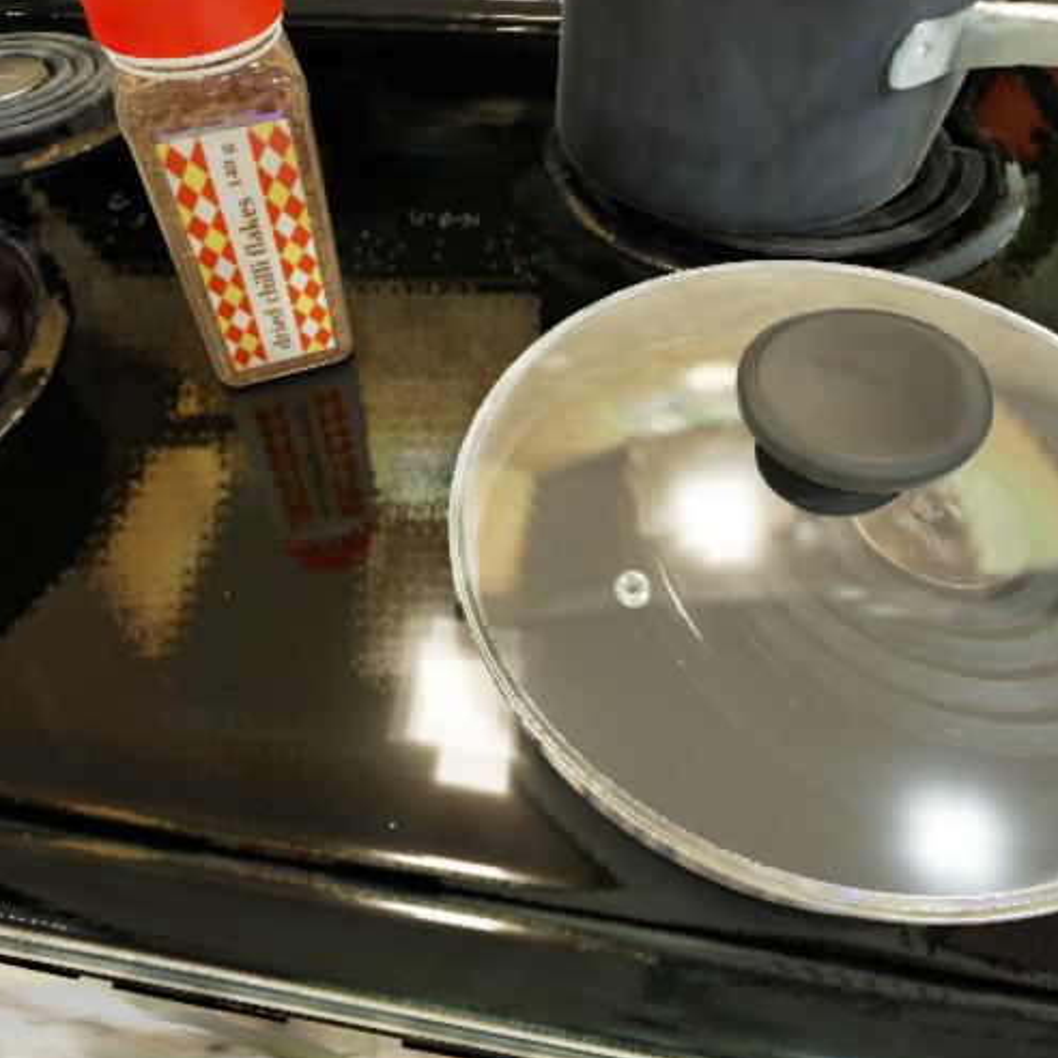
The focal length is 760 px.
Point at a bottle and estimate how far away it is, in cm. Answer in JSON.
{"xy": [205, 110], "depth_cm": 22.1}
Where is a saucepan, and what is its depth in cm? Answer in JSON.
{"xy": [816, 112], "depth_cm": 28.2}
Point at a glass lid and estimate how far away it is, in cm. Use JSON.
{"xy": [715, 499], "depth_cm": 19.5}
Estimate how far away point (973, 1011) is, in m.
0.168
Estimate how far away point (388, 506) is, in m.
0.269
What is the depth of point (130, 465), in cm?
28.4
